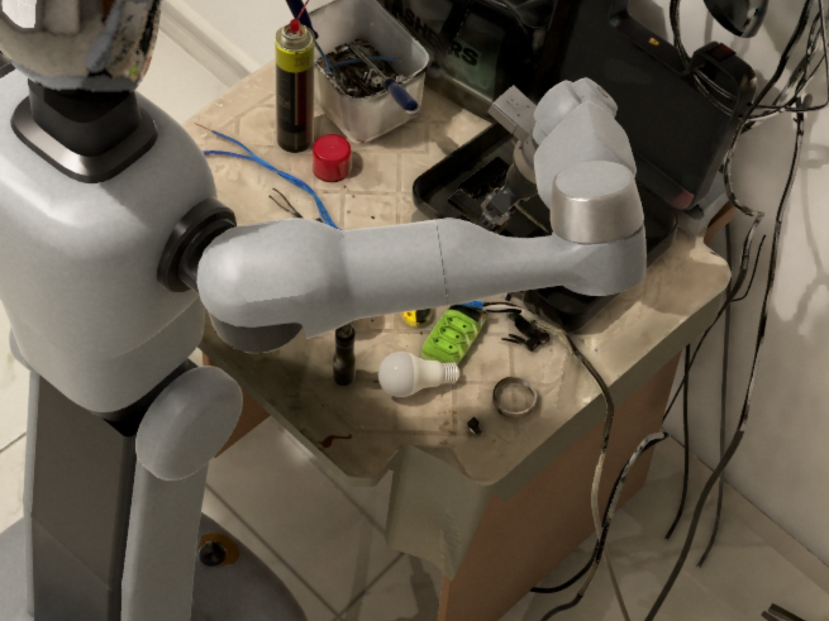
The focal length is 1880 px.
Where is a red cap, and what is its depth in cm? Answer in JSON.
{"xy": [332, 149], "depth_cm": 262.8}
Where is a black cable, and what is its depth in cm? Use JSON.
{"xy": [768, 86], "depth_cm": 243.7}
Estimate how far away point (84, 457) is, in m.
2.26
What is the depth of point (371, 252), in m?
1.85
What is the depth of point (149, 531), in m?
2.30
